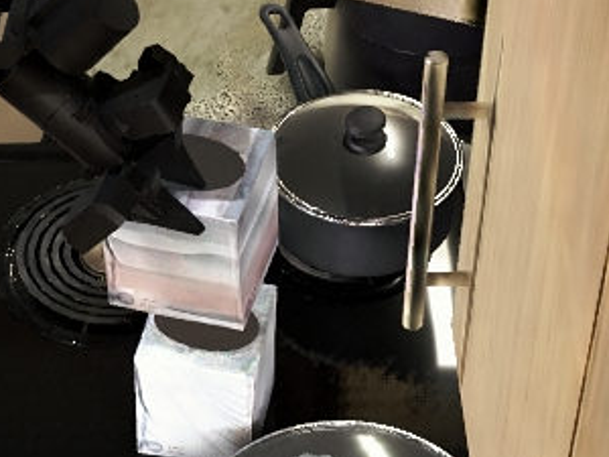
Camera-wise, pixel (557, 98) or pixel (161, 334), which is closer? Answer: pixel (557, 98)
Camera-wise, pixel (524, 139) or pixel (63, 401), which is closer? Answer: pixel (524, 139)
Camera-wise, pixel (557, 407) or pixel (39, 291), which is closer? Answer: pixel (557, 407)
